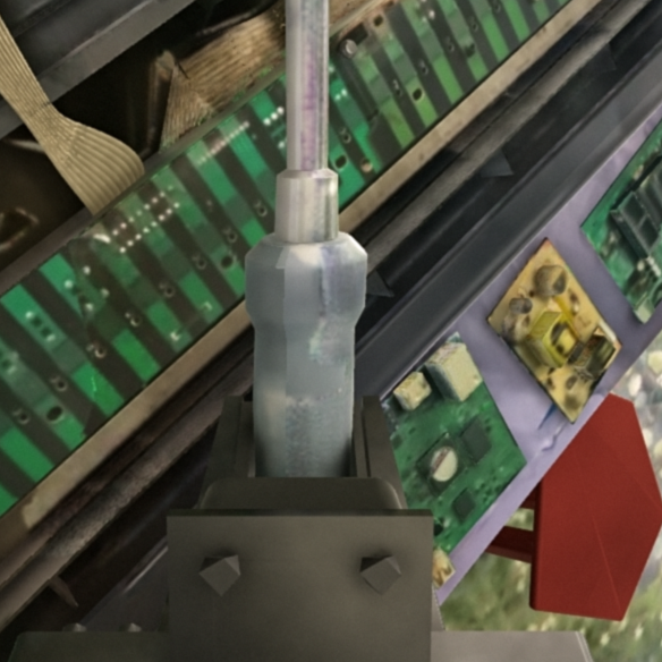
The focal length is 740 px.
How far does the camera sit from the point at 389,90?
0.924 feet

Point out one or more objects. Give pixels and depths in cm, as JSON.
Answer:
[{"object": "yellow power board", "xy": [566, 366], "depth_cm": 41.5}]

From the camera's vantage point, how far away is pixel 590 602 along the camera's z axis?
0.95 meters

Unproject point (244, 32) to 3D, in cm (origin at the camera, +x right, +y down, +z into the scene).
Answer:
(-3.2, -11.0, 27.3)

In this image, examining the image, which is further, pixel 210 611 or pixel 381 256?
pixel 381 256

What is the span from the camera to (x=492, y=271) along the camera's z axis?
330 millimetres

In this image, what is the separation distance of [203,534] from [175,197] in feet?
0.60

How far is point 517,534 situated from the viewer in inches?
38.97

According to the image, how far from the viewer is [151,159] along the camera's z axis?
27.0cm

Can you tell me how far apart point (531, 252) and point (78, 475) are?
0.857ft

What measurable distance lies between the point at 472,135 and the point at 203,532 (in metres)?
0.28

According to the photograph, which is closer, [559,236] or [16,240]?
[16,240]

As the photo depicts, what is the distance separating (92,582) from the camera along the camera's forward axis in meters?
0.28

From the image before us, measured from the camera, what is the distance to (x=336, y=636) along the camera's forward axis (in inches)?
3.00

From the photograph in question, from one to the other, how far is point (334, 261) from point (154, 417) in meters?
0.15

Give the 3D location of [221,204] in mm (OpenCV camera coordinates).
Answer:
(-37, -43, 251)

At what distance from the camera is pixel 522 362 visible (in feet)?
1.31

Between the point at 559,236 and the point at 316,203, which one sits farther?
the point at 559,236
